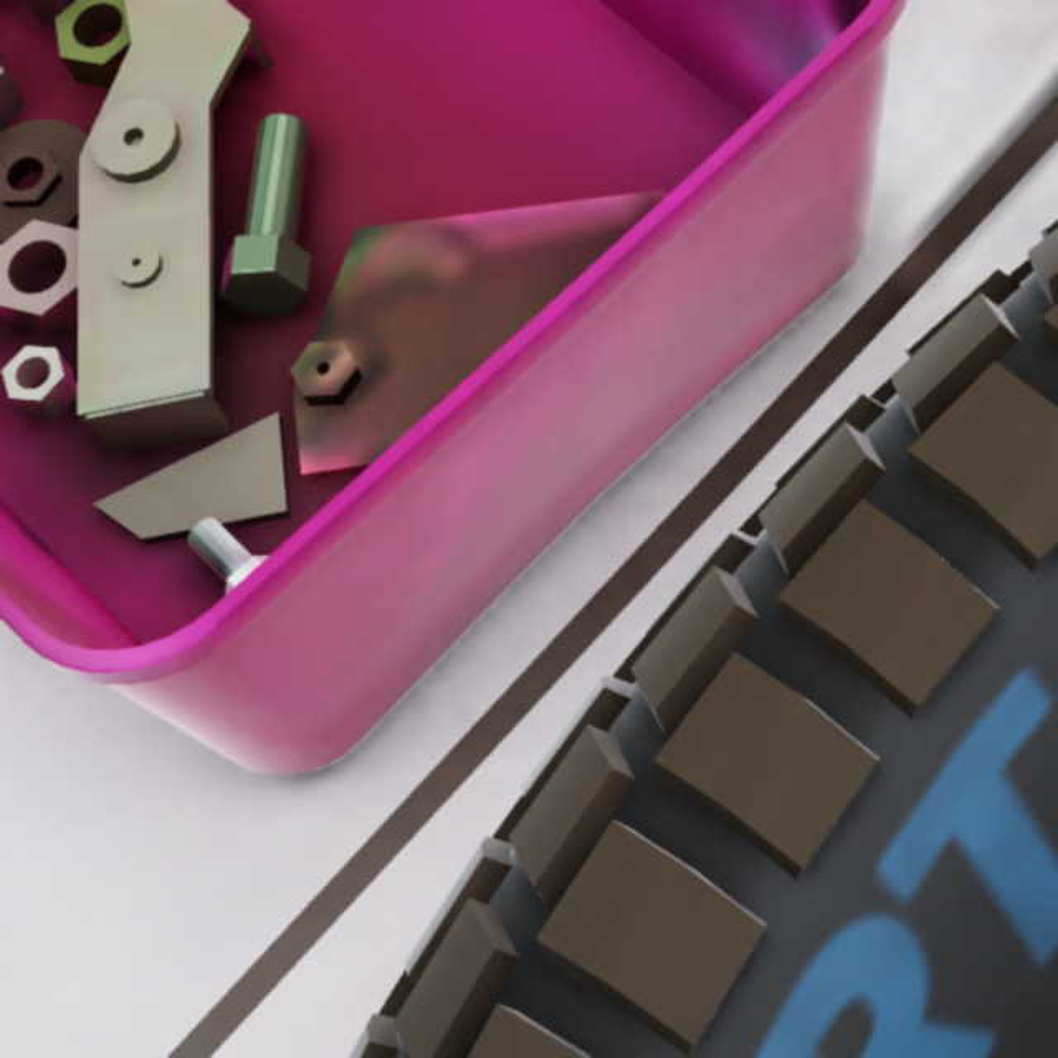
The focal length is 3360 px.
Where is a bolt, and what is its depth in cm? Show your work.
Pixel: (273, 252)
Edge pixels: (260, 317), (285, 114)
Size in the image = sqrt((285 - 260)**2 + (317 - 114)**2) = 205 px
Real size ~ 3.1 cm
Distance = focal length * real size / size in the image = 3360 * 3.1 / 205 = 50.8 cm
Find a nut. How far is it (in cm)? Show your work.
Pixel: (60, 386)
Edge pixels: (14, 357), (66, 408)
Size in the image = sqrt((66 - 14)**2 + (408 - 357)**2) = 73 px
Real size ~ 1.0 cm
Distance = focal length * real size / size in the image = 3360 * 1.0 / 73 = 46.0 cm
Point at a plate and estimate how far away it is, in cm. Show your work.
Pixel: (194, 495)
Edge pixels: (137, 537), (285, 463)
Size in the image = sqrt((285 - 137)**2 + (537 - 463)**2) = 165 px
Real size ~ 2.3 cm
Distance = focal length * real size / size in the image = 3360 * 2.3 / 165 = 46.8 cm
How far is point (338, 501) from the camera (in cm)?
39.4
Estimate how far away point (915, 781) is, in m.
0.24
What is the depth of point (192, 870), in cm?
45.3
